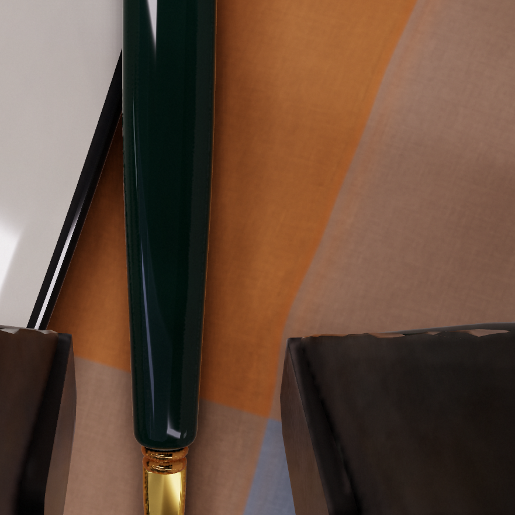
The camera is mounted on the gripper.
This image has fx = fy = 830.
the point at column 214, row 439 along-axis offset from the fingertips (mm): 29
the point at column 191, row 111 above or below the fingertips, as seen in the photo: above
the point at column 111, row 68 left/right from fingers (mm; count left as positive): +10
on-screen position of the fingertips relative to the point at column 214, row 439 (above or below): above
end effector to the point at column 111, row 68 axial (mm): 51
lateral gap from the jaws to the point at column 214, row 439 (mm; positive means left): -8
